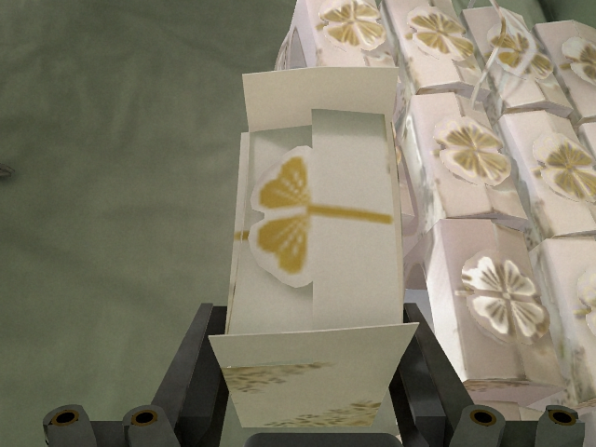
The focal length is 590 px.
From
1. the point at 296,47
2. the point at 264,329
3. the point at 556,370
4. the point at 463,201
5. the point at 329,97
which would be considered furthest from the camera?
the point at 296,47

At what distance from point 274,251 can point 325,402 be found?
2.47 inches

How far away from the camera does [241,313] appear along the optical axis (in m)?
0.172

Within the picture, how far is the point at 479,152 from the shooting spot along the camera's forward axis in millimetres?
340

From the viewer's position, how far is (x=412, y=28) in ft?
1.261

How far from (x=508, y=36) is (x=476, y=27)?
0.90 inches

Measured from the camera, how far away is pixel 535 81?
0.382 metres

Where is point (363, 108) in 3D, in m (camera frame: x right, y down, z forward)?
(0.023, -0.040, 0.202)

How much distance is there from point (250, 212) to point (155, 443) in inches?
3.28

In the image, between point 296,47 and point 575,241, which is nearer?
point 575,241

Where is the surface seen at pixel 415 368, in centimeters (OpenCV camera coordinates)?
(3.4, 4.1, 16.7)

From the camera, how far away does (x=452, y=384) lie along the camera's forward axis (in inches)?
6.22

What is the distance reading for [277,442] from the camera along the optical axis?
0.081m

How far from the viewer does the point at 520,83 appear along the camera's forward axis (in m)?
0.381

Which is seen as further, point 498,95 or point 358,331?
point 498,95

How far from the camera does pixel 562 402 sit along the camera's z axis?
0.306m

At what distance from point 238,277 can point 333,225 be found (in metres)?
0.033
